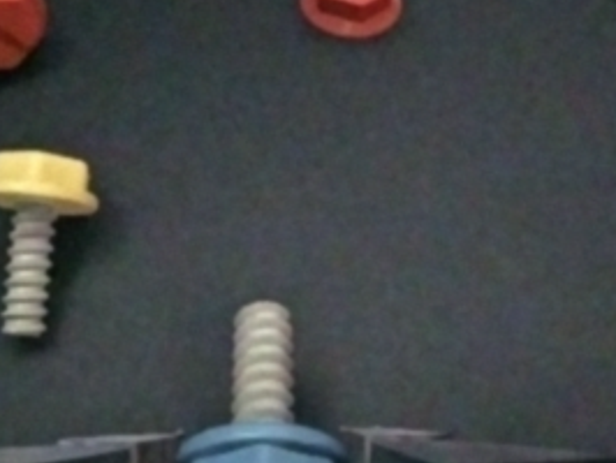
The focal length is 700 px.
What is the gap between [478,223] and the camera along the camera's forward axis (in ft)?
0.642

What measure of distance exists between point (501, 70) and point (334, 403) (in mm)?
121

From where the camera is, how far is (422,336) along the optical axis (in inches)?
7.13

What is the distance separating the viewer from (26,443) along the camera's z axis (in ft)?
0.544

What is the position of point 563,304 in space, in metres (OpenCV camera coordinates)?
(0.072, 0.020, 0.186)

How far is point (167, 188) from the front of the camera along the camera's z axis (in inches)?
7.78

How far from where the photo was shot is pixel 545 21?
230 mm

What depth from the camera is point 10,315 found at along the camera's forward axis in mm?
168

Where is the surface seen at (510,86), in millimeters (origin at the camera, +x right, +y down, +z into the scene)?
(65, -48, 217)

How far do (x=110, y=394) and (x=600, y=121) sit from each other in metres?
0.171

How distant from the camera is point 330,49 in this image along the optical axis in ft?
0.723

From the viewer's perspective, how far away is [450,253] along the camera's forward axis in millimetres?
191

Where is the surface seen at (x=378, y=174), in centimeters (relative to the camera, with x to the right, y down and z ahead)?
(2.0, -1.6, 20.1)

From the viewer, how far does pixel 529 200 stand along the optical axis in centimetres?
19.9

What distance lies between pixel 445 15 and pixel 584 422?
0.459 ft
